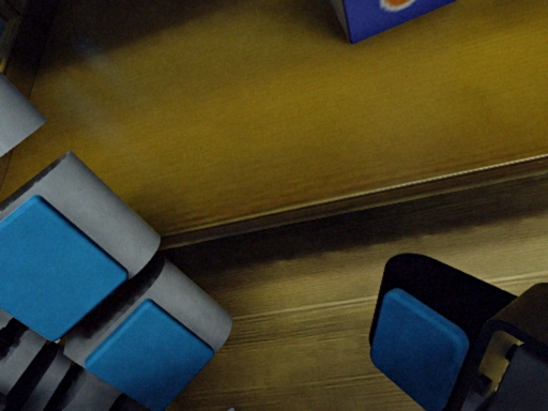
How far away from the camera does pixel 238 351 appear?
244 mm

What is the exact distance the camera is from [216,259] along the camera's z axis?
0.909 feet

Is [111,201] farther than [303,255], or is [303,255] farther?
[303,255]

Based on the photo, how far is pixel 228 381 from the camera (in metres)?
0.238

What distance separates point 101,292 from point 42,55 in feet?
0.716

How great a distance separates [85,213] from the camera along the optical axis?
0.071 metres

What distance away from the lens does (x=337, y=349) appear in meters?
0.225

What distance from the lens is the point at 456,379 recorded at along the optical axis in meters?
0.077

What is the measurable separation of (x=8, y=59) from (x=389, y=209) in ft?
0.764

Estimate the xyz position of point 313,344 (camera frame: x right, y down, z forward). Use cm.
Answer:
(2.3, 8.1, 23.1)

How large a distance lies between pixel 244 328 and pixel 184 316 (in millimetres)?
168

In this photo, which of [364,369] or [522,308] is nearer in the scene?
[522,308]

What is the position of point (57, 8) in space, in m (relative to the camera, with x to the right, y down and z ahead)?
(-0.139, -0.127, 0.254)

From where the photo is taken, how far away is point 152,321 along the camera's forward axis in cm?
8.4

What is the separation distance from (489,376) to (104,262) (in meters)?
0.080

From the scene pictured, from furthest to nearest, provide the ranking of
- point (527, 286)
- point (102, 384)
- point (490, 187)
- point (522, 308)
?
1. point (490, 187)
2. point (527, 286)
3. point (102, 384)
4. point (522, 308)

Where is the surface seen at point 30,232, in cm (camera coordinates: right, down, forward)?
(-4.1, 0.5, 6.6)

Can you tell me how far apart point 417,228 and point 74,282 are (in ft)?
0.688

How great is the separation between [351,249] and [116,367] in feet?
0.607

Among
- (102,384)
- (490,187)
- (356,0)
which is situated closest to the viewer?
(102,384)

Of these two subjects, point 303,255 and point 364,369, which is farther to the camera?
point 303,255

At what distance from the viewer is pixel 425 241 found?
23.6cm

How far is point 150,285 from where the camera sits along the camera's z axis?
85 mm
